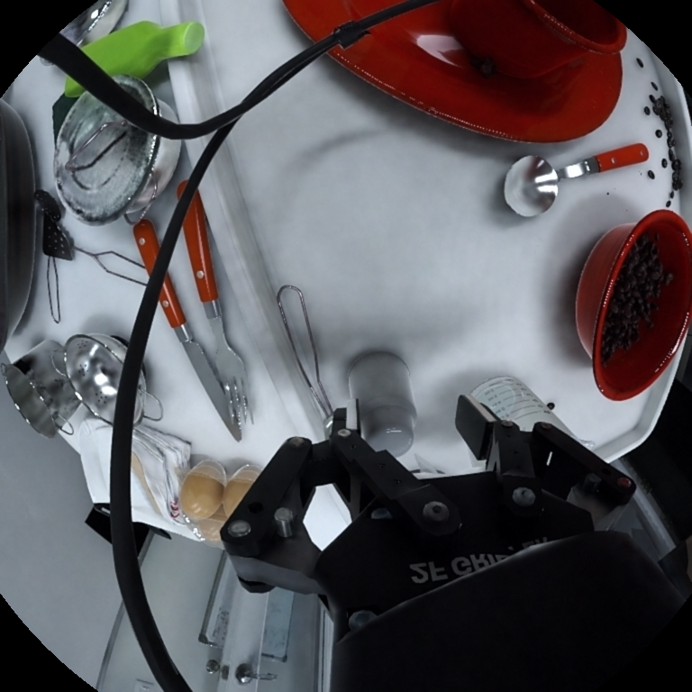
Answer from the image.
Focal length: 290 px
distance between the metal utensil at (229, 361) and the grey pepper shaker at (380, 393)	121 mm
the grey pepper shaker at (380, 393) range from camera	170 mm
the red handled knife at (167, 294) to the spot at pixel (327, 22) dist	209 mm
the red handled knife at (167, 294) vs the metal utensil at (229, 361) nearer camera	The red handled knife
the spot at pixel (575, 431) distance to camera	260 mm
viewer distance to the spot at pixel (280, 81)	80 mm
